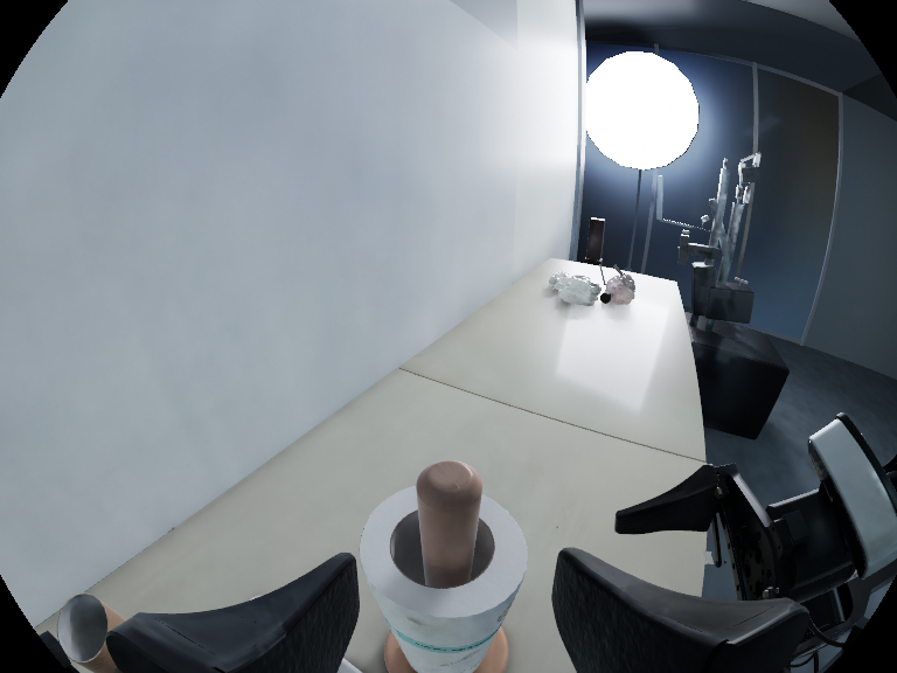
From the end effector fingertips to the wooden paper towel holder at (438, 495) it is 3.6 centimeters.
Seen from the gripper's frame, the fingertips reach pixel (485, 587) by moving 1.3 centimeters to the right, 3.4 centimeters down and 4.4 centimeters forward.
The side of the gripper that pixel (683, 510) is on is the right.
The side-to-side move that centers the gripper on pixel (539, 571) is 11.0 centimeters to the right.
Along where the gripper points, the separation between its tips and pixel (539, 571) is 29.3 centimeters.
